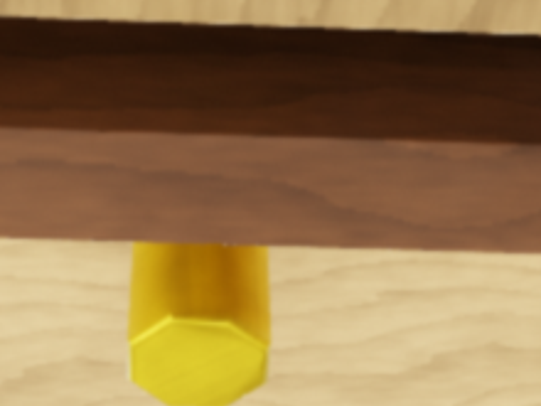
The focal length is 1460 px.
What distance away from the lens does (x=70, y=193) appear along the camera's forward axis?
13.6 cm

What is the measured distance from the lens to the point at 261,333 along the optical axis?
0.529 feet

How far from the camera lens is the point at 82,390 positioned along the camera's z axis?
0.229m

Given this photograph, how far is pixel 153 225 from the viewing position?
0.457 feet

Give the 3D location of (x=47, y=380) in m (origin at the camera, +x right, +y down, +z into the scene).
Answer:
(-0.035, 0.028, 0.227)

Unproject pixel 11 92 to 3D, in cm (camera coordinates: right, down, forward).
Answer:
(-2.4, -1.0, 13.5)

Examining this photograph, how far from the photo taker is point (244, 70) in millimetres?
139

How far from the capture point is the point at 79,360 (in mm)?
224

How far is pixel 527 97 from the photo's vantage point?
0.139 metres

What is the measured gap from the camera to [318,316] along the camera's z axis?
21.9 cm

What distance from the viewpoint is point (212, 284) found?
161mm

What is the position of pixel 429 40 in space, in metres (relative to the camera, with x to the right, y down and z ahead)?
(0.016, -0.016, 0.145)
